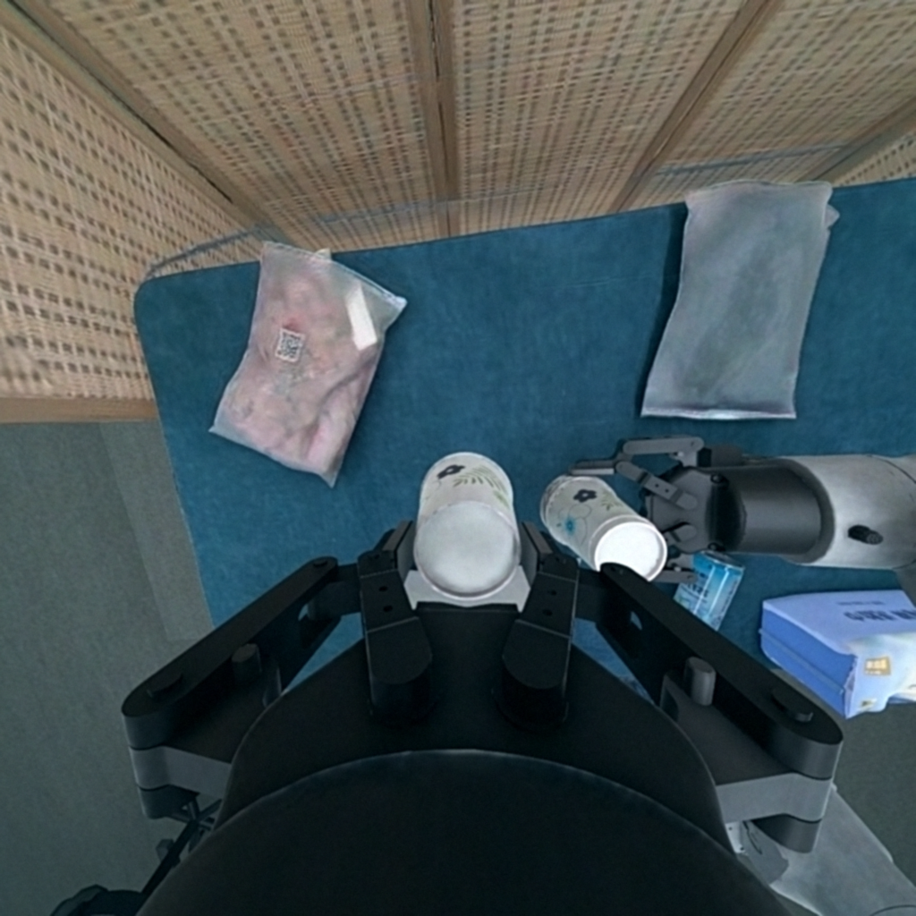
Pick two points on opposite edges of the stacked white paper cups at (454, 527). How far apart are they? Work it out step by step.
True size ≈ 5.0 cm
Edges: (415, 534), (515, 518)
Apparent size = √((515 - 415)² + (534 - 518)²) = 101 px
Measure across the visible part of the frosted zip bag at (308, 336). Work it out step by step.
True size ≈ 27.0 cm
Edges: (262, 452), (338, 262)
Apparent size = √((338 - 262)² + (452 - 262)²) = 205 px
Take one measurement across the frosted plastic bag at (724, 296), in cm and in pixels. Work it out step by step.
True size ≈ 17.4 cm
Edges: (679, 288), (809, 313)
Apparent size = √((809 - 679)² + (313 - 288)²) = 132 px
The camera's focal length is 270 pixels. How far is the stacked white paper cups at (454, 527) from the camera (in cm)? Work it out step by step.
Distance from the camera = focal length × true size / apparent size = 270 × 5.0 / 101 = 13.4 cm
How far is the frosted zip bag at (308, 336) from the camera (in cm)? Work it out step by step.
Distance from the camera = focal length × true size / apparent size = 270 × 27.0 / 205 = 35.6 cm
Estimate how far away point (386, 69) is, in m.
0.44
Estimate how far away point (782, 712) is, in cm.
5.1
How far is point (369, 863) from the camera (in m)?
0.02
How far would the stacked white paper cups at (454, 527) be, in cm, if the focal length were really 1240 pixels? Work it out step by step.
Distance from the camera = focal length × true size / apparent size = 1240 × 5.0 / 101 = 61.4 cm
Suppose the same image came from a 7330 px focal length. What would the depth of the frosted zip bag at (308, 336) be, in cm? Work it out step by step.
Distance from the camera = focal length × true size / apparent size = 7330 × 27.0 / 205 = 965.4 cm
